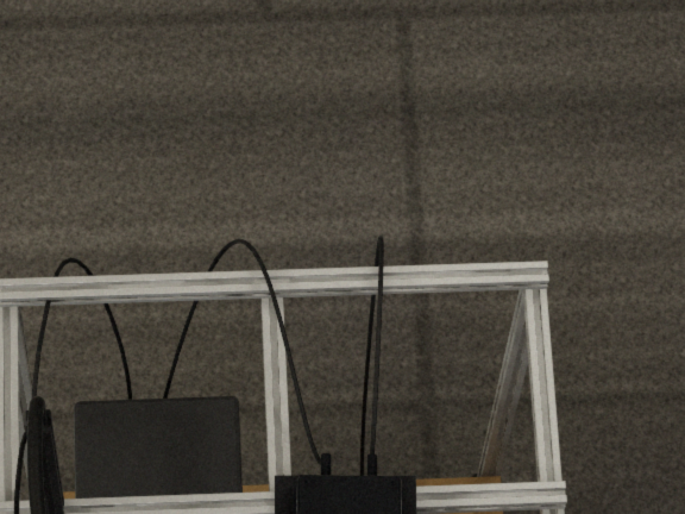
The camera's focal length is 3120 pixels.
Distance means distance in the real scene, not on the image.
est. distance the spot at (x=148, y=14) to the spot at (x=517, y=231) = 1.7 ft
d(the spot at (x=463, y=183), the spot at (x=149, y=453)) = 2.5 ft
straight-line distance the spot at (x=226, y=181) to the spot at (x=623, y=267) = 1.5 ft
